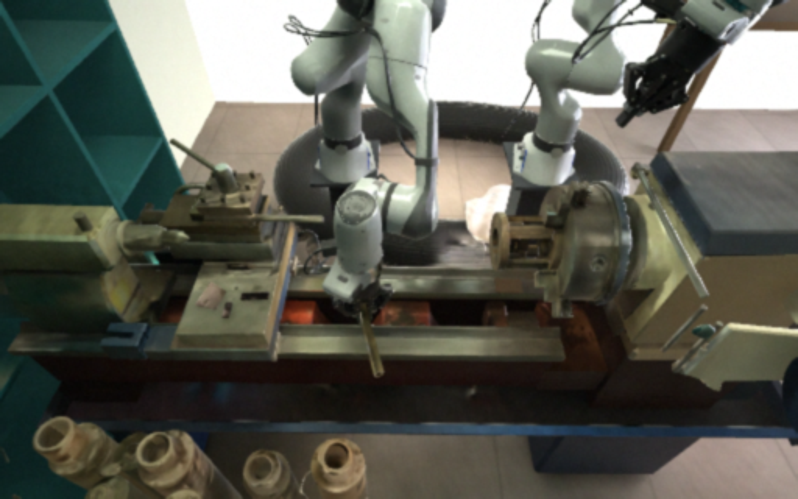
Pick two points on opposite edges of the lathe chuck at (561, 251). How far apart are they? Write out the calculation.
True span ~ 22.0 cm
Edges: (519, 269), (629, 224)
Span in pixels = sqrt((629 - 519)**2 + (269 - 224)**2) = 119 px
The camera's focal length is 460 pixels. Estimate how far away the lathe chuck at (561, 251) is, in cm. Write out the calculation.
Depth = focal length * true span / span in pixels = 460 * 22.0 / 119 = 85.0 cm
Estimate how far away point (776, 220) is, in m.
0.775
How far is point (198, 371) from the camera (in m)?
1.155
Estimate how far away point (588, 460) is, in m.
1.507
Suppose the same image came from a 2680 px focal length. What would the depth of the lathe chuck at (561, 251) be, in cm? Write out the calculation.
Depth = focal length * true span / span in pixels = 2680 * 22.0 / 119 = 495.5 cm
